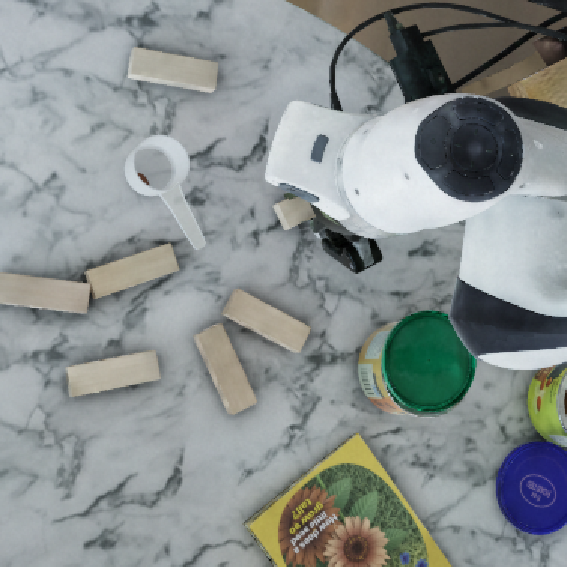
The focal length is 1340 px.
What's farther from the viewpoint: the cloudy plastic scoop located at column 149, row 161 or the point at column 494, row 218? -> the cloudy plastic scoop located at column 149, row 161
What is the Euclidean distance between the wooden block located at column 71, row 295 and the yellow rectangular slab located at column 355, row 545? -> 12.9 in
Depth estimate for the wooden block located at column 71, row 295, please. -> 43.9 in
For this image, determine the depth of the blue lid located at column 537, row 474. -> 48.9 in
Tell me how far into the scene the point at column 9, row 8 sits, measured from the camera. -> 44.5 in
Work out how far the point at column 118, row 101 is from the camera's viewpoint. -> 45.4 in
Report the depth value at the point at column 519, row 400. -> 49.0 in
